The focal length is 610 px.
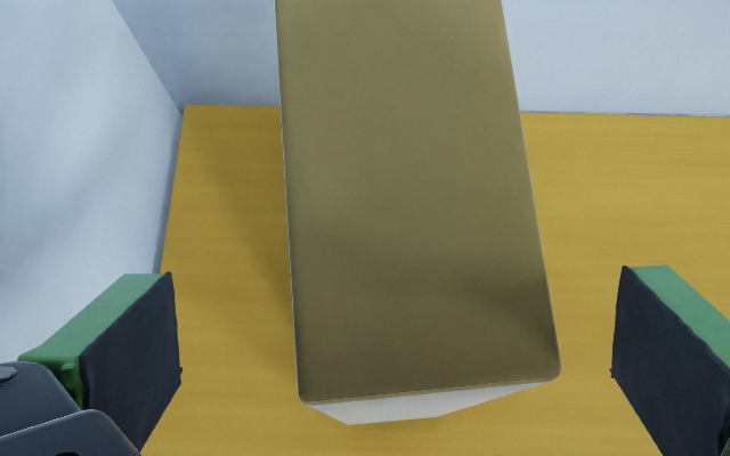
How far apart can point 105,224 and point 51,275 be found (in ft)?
0.16

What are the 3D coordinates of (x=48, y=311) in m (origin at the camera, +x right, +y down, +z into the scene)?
(-0.124, 0.033, 0.240)

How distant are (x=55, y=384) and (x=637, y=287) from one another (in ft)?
0.30

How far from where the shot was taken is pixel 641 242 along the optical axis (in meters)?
0.34

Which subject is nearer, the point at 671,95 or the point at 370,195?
the point at 370,195

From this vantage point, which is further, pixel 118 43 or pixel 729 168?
pixel 729 168

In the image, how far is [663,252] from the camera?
1.095 feet

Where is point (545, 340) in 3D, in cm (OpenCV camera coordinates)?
(3.4, 2.1, 11.6)

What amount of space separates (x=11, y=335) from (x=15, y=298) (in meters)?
0.01

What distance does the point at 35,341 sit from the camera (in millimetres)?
232

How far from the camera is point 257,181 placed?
352 mm

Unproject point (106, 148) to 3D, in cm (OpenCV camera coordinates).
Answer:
(-12.1, -3.7, 28.6)

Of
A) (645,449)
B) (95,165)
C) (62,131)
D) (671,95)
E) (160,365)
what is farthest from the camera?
(671,95)

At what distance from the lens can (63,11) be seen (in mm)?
244

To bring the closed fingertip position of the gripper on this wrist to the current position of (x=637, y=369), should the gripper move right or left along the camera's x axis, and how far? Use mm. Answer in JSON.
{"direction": "right", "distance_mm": 43}

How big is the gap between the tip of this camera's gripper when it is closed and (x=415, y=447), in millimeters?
195

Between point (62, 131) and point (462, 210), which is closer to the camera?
point (462, 210)

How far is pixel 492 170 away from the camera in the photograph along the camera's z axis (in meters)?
0.13

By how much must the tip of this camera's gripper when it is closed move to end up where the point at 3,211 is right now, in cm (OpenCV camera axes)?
(-13.0, -2.3, 7.8)

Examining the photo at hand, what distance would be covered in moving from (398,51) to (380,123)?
18 millimetres

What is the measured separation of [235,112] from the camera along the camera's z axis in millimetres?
366

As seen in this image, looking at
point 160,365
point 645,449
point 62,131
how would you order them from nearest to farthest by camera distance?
point 160,365
point 62,131
point 645,449

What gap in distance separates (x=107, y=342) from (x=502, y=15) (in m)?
0.11

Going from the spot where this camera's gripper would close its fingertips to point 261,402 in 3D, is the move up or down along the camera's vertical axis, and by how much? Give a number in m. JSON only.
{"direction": "down", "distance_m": 0.071}

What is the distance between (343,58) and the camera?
0.451ft

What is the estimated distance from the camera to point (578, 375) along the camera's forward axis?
0.31m

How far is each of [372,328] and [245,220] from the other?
0.24 m
